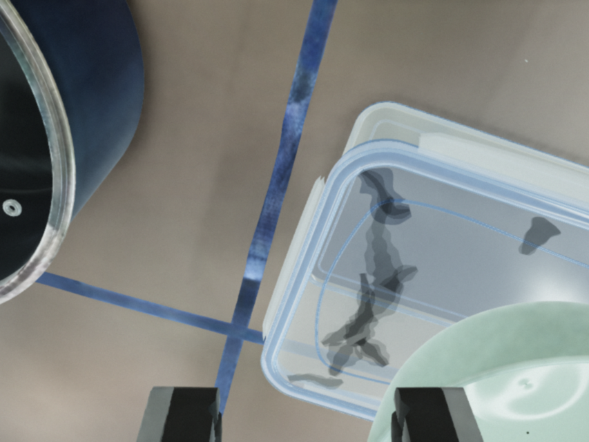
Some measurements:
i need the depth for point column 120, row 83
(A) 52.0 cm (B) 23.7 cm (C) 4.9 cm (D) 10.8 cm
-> (B)
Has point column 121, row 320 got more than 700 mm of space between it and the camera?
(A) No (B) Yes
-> (A)
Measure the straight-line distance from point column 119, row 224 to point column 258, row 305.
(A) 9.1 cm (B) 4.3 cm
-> (A)
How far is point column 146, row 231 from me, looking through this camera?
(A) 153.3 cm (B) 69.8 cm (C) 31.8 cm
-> (C)
